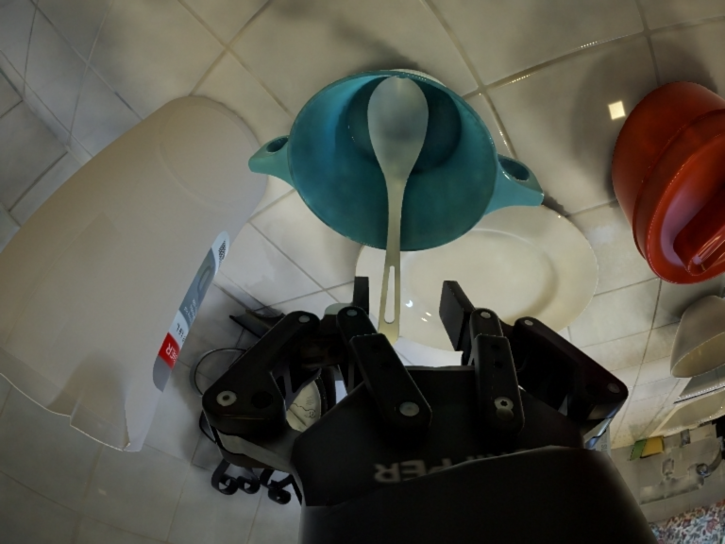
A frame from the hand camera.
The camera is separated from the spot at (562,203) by 18.9 cm.
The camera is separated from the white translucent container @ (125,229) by 11.4 cm.
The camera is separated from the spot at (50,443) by 16.5 cm.
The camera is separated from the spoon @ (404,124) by 16.0 cm.
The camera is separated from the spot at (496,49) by 12.7 cm.
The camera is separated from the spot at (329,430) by 7.2 cm.
